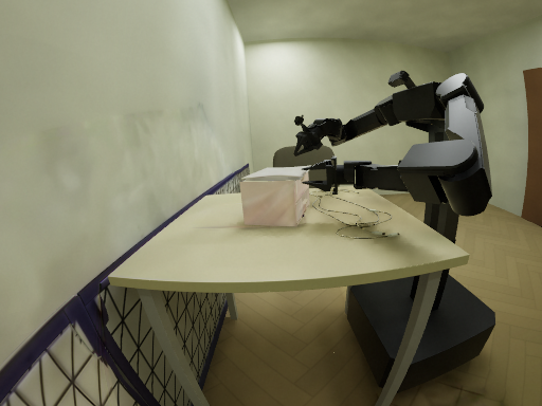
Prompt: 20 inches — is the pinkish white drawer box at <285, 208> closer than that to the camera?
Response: No.

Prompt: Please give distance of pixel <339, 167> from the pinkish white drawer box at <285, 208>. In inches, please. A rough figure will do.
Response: 7

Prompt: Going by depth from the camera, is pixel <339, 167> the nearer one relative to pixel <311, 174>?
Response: Yes.

